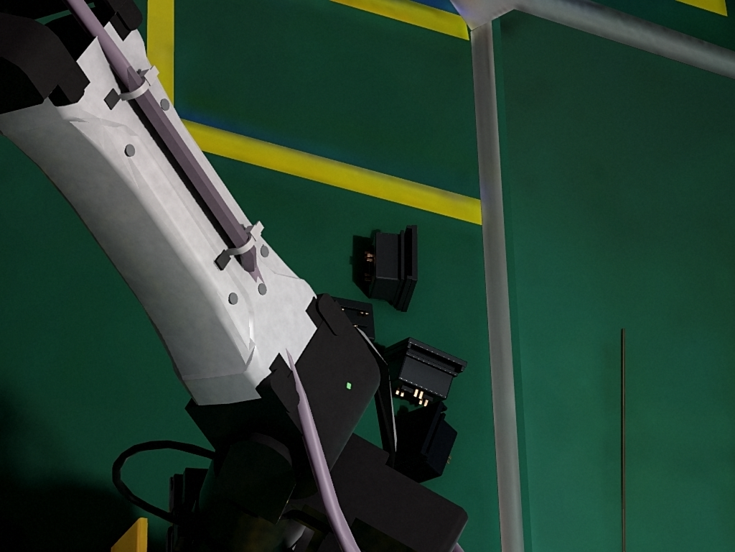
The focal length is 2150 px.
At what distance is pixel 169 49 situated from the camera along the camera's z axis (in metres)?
1.51

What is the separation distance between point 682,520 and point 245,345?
642 mm

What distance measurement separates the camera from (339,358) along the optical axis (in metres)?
1.00

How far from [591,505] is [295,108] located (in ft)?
1.15

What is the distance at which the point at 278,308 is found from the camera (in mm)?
976

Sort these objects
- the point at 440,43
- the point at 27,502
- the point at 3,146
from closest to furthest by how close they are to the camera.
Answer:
1. the point at 27,502
2. the point at 3,146
3. the point at 440,43

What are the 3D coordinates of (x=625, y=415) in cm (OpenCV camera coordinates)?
(18.6, 10.0, 154.5)

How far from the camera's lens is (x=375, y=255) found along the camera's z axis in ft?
4.84

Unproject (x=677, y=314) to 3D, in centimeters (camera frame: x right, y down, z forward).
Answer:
(23.3, 2.9, 161.7)

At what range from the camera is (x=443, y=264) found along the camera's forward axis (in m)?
1.53

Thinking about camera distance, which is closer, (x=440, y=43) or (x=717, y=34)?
(x=440, y=43)

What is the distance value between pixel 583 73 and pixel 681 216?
138mm

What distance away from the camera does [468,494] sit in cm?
144.7

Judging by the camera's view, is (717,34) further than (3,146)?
Yes

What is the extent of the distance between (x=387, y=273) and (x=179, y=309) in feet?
1.69

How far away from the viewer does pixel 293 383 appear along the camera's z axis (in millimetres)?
977

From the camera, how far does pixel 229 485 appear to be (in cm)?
101.7
